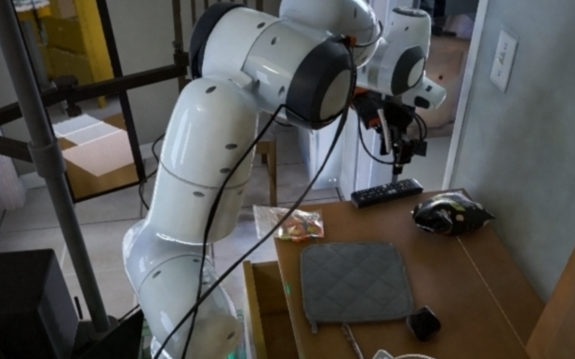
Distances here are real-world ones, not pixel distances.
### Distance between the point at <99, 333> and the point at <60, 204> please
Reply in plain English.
Looks like 0.33m.

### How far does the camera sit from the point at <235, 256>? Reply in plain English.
Depth: 2.44m.

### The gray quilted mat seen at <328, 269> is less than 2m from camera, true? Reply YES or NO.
YES

